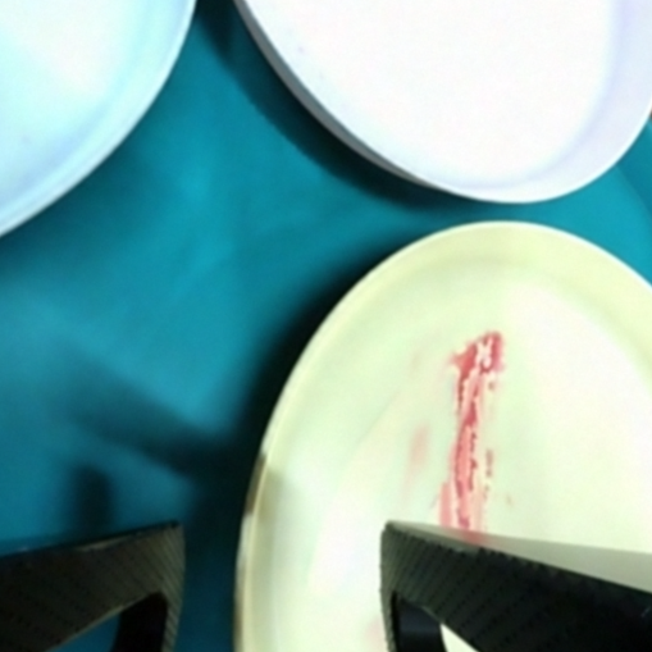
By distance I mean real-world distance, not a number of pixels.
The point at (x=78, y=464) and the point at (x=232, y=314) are 48mm apart.
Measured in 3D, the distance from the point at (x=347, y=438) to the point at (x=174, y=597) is 60mm.
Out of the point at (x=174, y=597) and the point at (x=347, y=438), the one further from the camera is the point at (x=347, y=438).
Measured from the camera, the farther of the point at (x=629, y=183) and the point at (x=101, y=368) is the point at (x=629, y=183).
